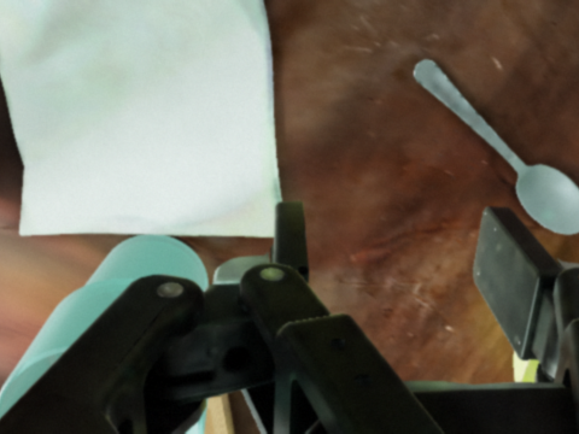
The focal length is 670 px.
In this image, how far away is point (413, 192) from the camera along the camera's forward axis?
1.282 ft

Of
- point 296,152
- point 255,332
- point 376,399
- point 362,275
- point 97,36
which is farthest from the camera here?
point 362,275

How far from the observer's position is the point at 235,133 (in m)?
0.372

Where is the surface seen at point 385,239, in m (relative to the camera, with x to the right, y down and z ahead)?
(0.058, 0.013, 0.401)

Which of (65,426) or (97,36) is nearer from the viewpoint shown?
(65,426)

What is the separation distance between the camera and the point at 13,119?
0.366 m

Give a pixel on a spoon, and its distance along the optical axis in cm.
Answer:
(557, 206), 38.6 cm

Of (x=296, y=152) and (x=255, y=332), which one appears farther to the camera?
(x=296, y=152)

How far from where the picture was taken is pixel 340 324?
0.334 ft

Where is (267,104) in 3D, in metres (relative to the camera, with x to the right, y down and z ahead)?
(-0.012, -0.062, 0.367)

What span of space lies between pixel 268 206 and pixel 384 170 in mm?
70

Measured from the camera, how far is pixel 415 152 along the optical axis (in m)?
0.382

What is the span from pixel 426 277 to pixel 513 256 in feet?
0.875

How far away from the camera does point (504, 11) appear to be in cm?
35.4

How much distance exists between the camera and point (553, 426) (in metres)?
0.092

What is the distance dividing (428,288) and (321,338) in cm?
32.7

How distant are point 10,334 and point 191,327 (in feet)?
1.138

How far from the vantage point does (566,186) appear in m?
0.382
